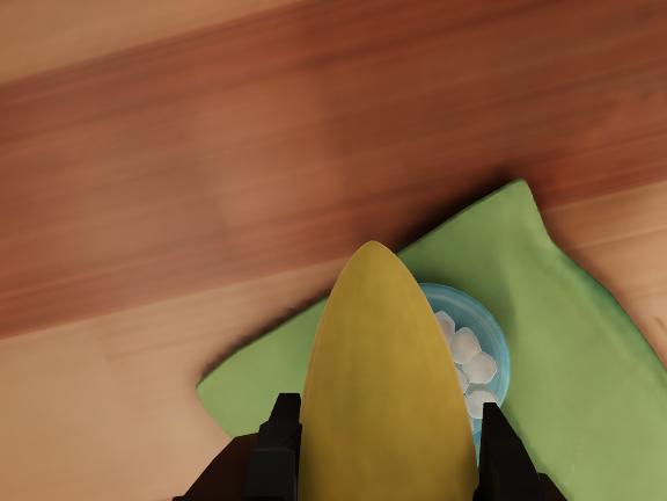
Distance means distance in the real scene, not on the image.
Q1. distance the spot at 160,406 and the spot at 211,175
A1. I'd say 6.6 cm.

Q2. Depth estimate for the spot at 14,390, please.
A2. Somewhere near 19.9 cm.

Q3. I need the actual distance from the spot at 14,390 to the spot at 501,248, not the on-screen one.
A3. Just about 13.1 cm.

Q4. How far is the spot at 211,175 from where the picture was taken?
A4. Maybe 17.5 cm.

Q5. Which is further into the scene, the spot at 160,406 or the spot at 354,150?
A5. The spot at 160,406 sits farther back.

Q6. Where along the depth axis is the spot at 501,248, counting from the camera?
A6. Its depth is about 17.4 cm.

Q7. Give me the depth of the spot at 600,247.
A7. Looks like 17.9 cm.

